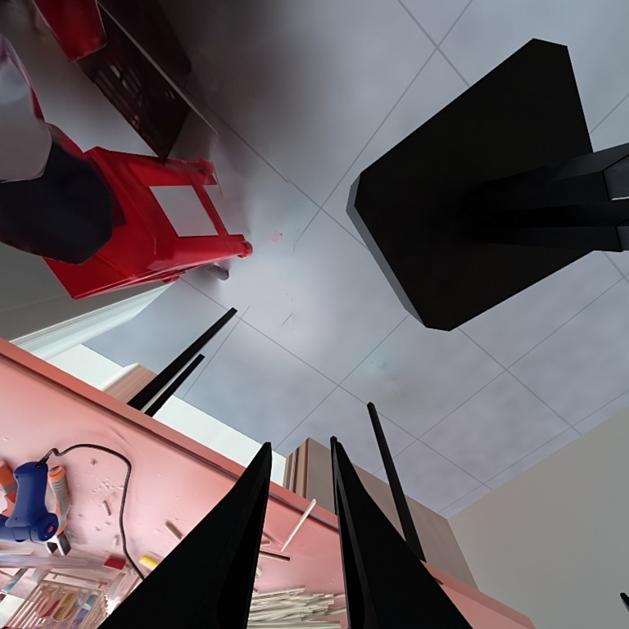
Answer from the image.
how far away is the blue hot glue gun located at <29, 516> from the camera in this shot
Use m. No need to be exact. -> Somewhere near 0.30 meters.
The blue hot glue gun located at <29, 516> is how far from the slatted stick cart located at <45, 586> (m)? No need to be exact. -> My estimate is 0.22 meters.
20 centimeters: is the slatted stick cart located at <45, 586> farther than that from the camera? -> yes
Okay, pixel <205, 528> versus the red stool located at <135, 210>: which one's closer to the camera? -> The closer one is pixel <205, 528>.
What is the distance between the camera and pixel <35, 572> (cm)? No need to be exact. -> 37 centimeters, roughly.
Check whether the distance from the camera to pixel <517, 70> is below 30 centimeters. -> no
